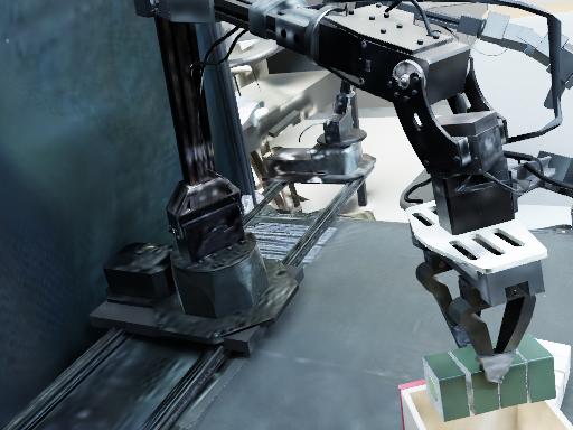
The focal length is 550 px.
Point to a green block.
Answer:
(538, 393)

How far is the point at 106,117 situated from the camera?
85.0 centimetres

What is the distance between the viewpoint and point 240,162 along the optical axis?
1085mm

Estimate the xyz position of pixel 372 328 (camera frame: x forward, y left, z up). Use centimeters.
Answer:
(73.7, -11.4, -15.1)

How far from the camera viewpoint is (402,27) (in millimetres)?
389

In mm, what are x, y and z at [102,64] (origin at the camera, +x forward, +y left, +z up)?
(832, 276, 226)

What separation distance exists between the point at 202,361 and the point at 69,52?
47.8 centimetres

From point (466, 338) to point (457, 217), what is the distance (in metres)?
0.121

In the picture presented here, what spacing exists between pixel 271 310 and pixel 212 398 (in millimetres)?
141

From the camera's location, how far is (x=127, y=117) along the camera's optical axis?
2.844 ft

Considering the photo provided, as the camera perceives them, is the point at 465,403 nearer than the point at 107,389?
Yes

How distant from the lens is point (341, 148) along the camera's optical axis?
3.808ft

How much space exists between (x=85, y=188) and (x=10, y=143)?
5.13 inches

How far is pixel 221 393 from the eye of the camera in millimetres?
670

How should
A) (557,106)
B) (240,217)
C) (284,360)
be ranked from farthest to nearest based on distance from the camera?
(240,217), (284,360), (557,106)

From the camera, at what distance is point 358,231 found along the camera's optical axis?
0.994 m

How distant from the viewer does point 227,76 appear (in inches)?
39.64

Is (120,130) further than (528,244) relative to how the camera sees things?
Yes
